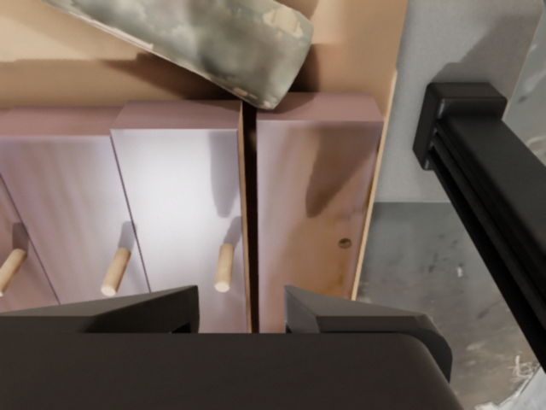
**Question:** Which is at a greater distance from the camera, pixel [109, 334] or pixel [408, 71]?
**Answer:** Pixel [408, 71].

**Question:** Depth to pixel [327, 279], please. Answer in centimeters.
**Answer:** About 17.4 centimetres.

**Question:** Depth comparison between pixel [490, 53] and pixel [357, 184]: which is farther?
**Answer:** Pixel [490, 53].

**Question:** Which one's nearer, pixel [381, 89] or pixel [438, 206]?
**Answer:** Pixel [381, 89].

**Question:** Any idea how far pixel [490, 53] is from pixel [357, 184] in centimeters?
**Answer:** About 81.4 centimetres.

